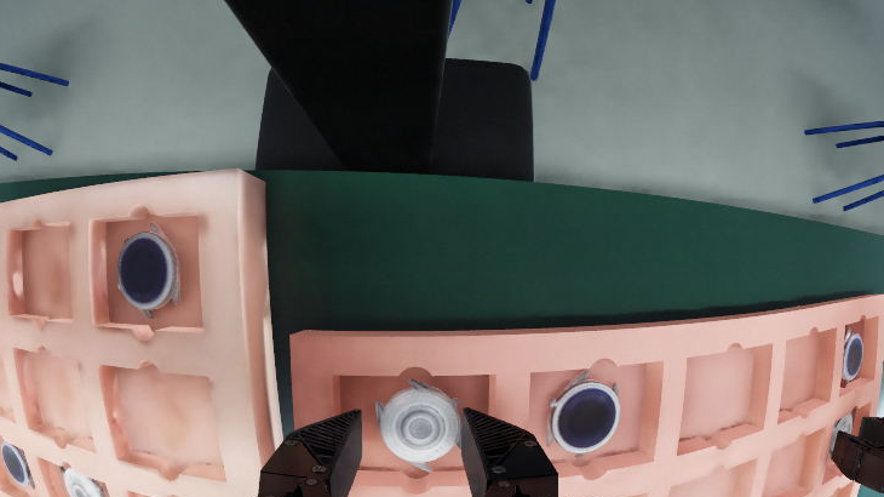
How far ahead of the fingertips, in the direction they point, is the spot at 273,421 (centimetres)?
0.9 cm
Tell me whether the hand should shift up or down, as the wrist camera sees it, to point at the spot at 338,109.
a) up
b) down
a)
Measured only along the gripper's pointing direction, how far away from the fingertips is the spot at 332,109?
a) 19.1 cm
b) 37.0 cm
a)
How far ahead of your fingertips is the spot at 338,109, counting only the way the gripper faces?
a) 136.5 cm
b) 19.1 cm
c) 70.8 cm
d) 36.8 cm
b)
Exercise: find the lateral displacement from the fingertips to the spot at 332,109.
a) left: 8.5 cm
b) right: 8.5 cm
a)
